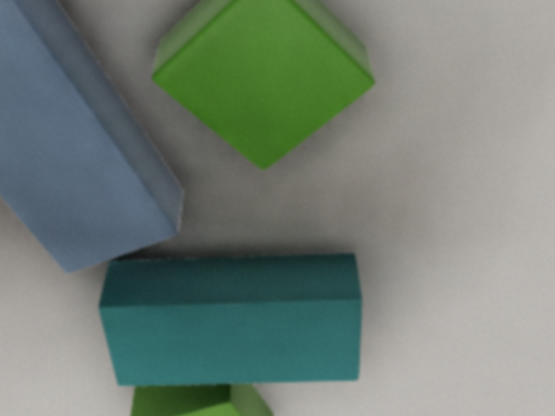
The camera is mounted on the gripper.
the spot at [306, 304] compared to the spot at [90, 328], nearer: The spot at [306, 304]
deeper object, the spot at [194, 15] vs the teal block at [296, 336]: The teal block at [296, 336]
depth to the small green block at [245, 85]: 129 millimetres
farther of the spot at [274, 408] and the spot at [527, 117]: The spot at [274, 408]
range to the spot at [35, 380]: 204 millimetres
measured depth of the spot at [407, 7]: 137 millimetres
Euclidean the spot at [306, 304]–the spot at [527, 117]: 60 millimetres
